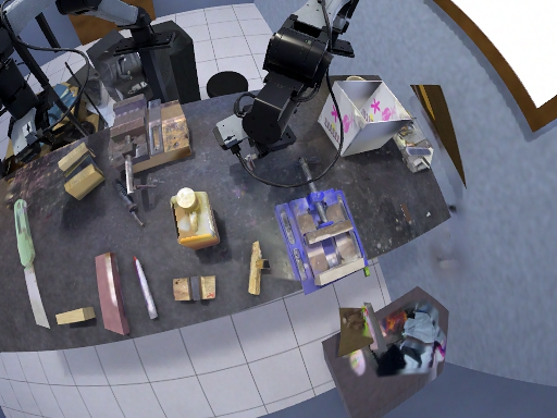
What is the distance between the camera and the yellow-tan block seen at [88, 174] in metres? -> About 0.40m
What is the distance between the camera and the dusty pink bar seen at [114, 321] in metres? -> About 0.36m
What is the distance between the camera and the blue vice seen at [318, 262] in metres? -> About 0.46m
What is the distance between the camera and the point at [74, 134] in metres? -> About 1.09m
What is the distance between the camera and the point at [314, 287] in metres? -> About 0.47m
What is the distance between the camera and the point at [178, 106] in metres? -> About 0.49m
